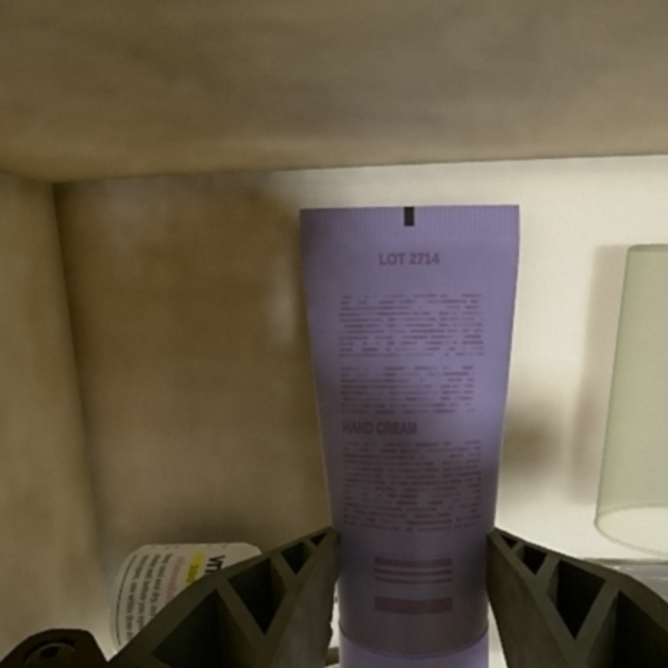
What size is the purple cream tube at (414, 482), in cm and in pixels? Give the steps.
Physical span: about 8.4 cm
Opposite edges: (409, 207), (418, 654)
Span in pixels = sqrt((418 - 409)^2 + (654 - 207)^2) = 447 px
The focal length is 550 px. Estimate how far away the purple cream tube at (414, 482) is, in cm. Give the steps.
Depth = focal length * physical span / span in pixels = 550 * 8.4 / 447 = 10.3 cm
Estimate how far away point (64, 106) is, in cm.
7.8
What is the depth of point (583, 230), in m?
0.14
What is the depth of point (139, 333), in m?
0.15
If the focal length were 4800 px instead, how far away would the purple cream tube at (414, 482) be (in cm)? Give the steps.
Depth = focal length * physical span / span in pixels = 4800 * 8.4 / 447 = 90.2 cm
